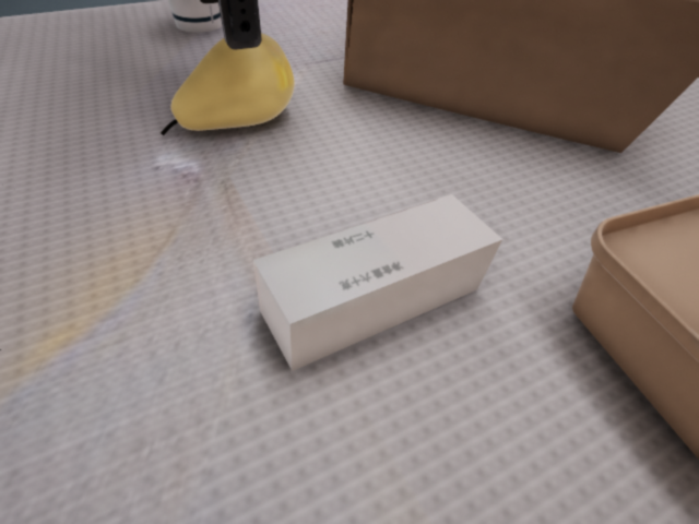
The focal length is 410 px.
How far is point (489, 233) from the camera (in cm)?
19.9
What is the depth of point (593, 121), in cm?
31.1
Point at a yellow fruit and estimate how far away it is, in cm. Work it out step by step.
Location: (246, 82)
Edges: (177, 90), (292, 74)
Size in the image = √((292 − 177)² + (90 − 74)²) = 116 px
Real size ≈ 8.5 cm
Distance from the camera = focal length × real size / size in the image = 410 × 8.5 / 116 = 30.0 cm
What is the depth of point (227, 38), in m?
0.249
